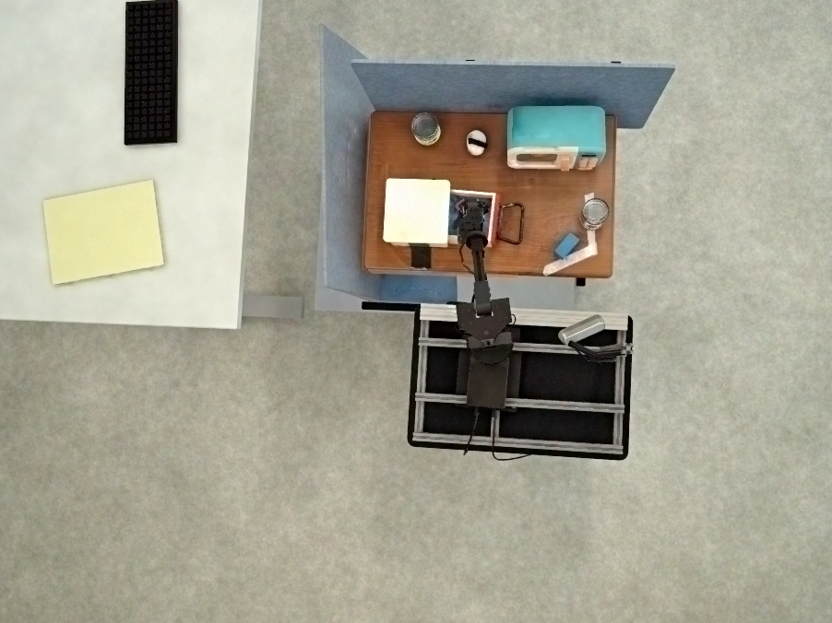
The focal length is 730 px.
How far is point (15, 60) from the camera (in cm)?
182.3
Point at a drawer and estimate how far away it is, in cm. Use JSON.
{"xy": [496, 223], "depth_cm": 167.0}
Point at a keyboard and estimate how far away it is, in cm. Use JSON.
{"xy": [161, 107], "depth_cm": 176.7}
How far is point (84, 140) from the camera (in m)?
1.79
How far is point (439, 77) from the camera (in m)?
1.58
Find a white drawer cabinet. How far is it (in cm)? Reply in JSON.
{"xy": [414, 198], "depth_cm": 167.3}
